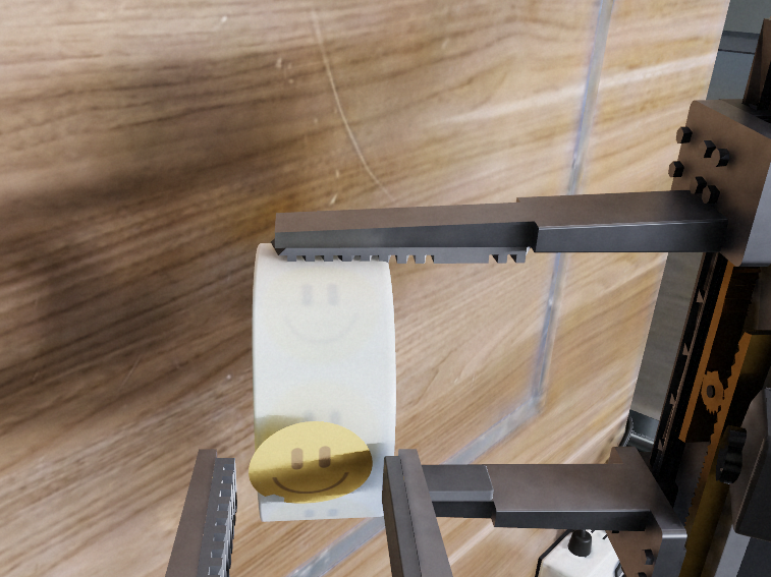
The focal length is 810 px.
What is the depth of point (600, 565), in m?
0.77
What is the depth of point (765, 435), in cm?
15.5
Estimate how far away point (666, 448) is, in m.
0.22
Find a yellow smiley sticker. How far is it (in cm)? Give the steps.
Position in the image: (280, 460)
Endpoints: (250, 462), (372, 462)
Apparent size = 372 - 250 = 122 px
Actual size ≈ 2.5 cm
Depth = focal length · actual size / apparent size = 810 · 2.5 / 122 = 16.6 cm
